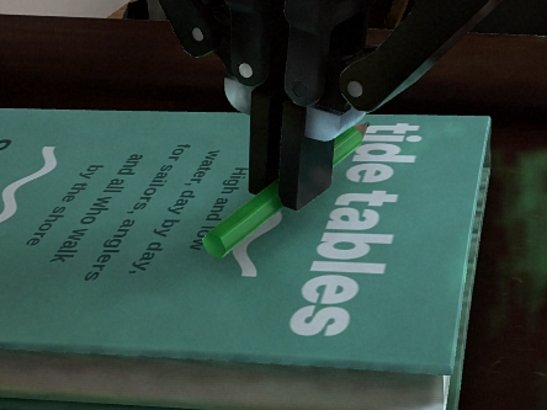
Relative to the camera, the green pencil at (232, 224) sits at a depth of 328 millimetres.
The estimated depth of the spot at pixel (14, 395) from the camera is 330 millimetres.
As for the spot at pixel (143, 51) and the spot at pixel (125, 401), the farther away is the spot at pixel (143, 51).
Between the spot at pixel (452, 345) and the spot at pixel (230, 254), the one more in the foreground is the spot at pixel (452, 345).
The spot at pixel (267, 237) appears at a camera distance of 349 millimetres.
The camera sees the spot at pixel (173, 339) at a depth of 307 millimetres.
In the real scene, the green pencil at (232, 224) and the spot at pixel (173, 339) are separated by 41 millimetres, point to point.
